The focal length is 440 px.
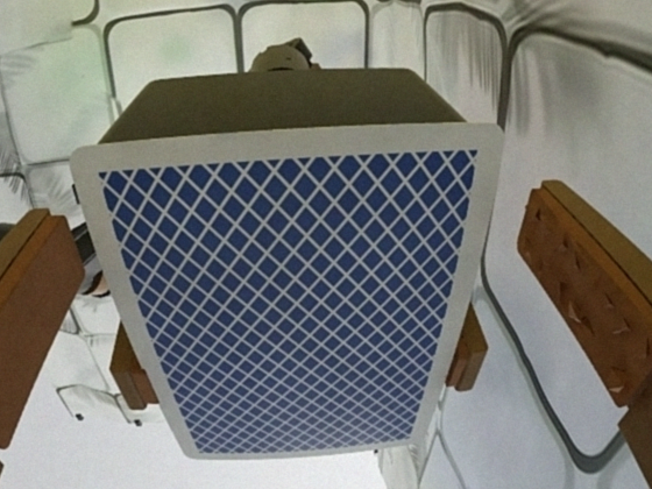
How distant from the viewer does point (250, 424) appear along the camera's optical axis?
0.093 m

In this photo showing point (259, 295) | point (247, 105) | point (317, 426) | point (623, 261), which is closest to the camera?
point (623, 261)

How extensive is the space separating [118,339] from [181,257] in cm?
3.4

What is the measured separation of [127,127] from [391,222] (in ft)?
0.386

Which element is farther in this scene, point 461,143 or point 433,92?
point 433,92

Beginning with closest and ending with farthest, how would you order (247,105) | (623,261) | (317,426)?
(623,261)
(317,426)
(247,105)

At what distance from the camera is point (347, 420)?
0.095m

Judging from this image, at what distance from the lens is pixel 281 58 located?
238mm

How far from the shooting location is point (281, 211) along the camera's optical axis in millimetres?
61

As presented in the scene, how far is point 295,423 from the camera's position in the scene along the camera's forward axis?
0.307 feet

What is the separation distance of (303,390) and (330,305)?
0.080 ft

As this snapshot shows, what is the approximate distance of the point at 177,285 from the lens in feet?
0.219

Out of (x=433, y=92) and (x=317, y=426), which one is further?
(x=433, y=92)

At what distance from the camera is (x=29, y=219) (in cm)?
5.7

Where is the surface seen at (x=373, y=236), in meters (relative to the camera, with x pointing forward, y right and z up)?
(0.065, 0.007, 0.001)

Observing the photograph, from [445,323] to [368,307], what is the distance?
0.053ft

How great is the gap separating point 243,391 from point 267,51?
0.239 metres

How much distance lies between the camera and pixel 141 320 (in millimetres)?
71

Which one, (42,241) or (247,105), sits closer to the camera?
(42,241)

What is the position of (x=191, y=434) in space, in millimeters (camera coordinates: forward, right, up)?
(94, -31, -46)

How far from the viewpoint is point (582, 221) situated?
56 millimetres

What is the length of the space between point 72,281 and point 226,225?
1.06 inches

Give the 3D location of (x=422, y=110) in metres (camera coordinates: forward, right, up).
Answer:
(0.153, 0.036, 0.048)
